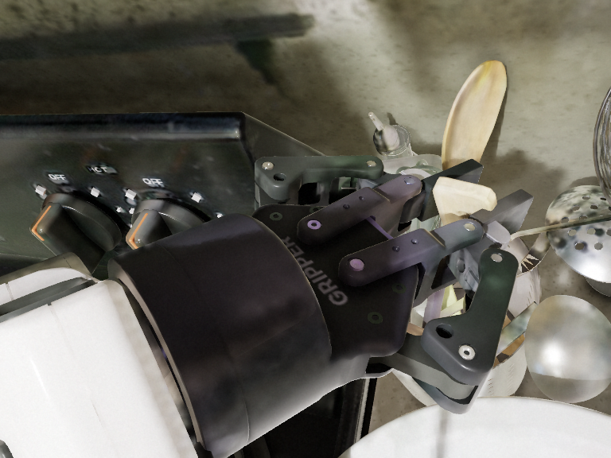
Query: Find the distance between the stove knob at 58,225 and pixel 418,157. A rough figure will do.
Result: 22 centimetres
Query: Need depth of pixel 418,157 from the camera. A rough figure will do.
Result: 33 centimetres
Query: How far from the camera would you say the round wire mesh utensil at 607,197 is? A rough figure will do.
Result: 27 centimetres
